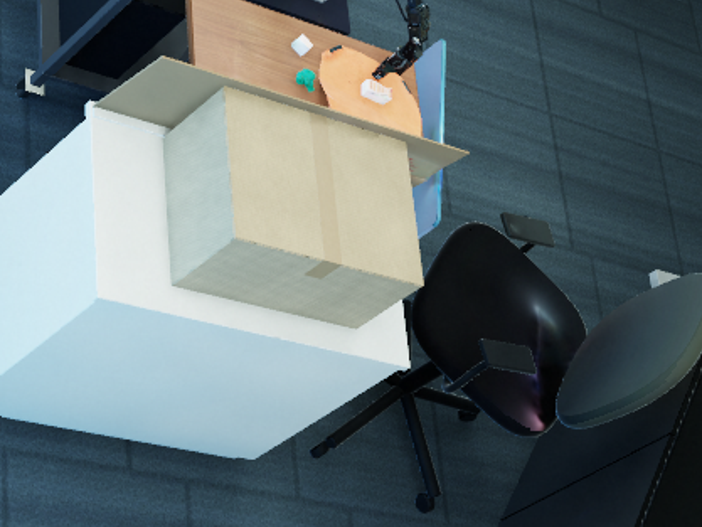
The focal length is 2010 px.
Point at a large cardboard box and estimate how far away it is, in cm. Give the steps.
Position in the image: (288, 199)
Endpoints: (165, 178), (417, 237)
Apparent size = √((417 − 165)² + (237 − 178)²) = 259 px
Real size ≈ 56.9 cm
Distance from the camera = focal length × real size ÷ apparent size = 2010 × 56.9 ÷ 259 = 441.6 cm
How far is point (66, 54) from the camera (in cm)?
497.3
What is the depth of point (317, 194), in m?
4.336
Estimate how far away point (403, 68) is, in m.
4.783
